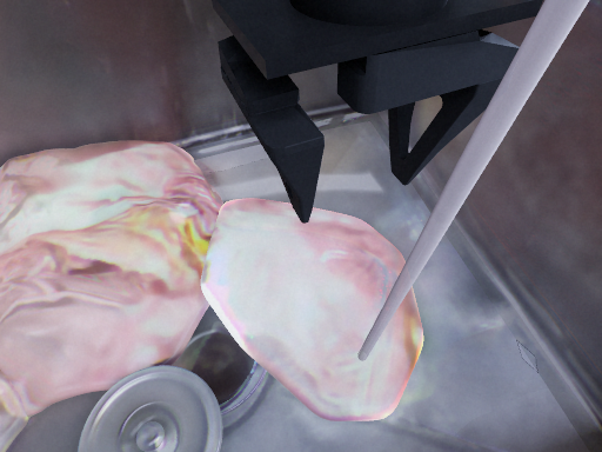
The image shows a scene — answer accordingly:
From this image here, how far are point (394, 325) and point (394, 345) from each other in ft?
0.046

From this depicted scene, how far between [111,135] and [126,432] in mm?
252

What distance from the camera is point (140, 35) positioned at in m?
0.309

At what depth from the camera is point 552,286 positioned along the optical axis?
28.0 cm

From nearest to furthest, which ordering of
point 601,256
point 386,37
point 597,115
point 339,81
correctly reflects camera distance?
point 386,37
point 339,81
point 597,115
point 601,256

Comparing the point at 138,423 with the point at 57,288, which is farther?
the point at 57,288

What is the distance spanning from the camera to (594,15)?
20.5cm

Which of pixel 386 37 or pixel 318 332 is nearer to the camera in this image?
pixel 386 37

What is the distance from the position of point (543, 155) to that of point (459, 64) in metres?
0.148

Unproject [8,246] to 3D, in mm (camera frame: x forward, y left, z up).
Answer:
(311, 227, -16)

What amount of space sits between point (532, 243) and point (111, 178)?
341mm

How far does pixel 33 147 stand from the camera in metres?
0.352

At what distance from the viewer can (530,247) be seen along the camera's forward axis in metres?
0.289

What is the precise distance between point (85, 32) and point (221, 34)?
10.1 centimetres

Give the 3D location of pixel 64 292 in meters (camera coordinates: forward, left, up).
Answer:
(0.277, 0.164, -0.046)

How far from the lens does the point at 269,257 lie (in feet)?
0.992

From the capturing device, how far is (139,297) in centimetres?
28.9

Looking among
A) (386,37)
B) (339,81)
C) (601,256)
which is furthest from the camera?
(601,256)

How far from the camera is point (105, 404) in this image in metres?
0.255

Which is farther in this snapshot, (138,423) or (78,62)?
(78,62)

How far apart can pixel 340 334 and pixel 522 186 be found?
16.5cm

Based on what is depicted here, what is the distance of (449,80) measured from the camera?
0.489 feet

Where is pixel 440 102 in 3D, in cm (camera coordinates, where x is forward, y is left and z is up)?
(34.7, -12.1, 10.7)
